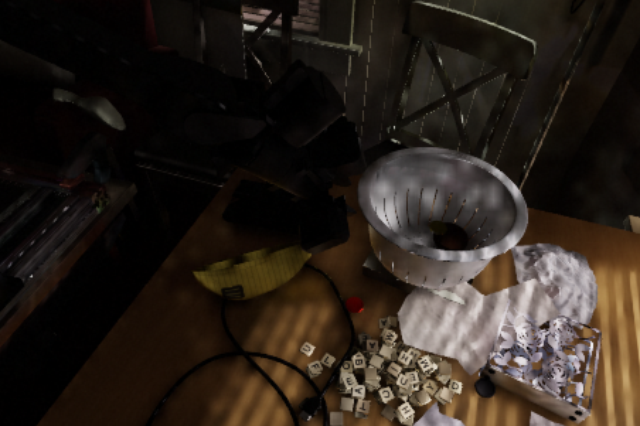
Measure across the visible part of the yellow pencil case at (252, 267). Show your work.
True span ≈ 7.6 cm
Edge pixels: (248, 251), (260, 294)
Span in the image = √((260 − 248)² + (294 − 251)²) = 45 px
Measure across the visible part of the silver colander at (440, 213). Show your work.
True span ≈ 25.3 cm
Edge pixels: (369, 236), (518, 188)
Span in the image = √((518 − 369)² + (236 − 188)²) = 157 px
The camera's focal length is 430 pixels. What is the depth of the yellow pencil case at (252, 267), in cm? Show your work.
Distance = focal length × true span / span in the image = 430 × 7.6 / 45 = 72.6 cm
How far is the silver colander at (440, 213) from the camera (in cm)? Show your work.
Distance = focal length × true span / span in the image = 430 × 25.3 / 157 = 69.3 cm
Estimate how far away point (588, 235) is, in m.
0.900
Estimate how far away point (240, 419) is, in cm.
60.6
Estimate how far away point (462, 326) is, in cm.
70.9
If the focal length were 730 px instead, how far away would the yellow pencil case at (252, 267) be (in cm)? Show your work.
Distance = focal length × true span / span in the image = 730 × 7.6 / 45 = 123.3 cm
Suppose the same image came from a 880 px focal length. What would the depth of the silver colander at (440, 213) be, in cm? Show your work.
Distance = focal length × true span / span in the image = 880 × 25.3 / 157 = 141.8 cm
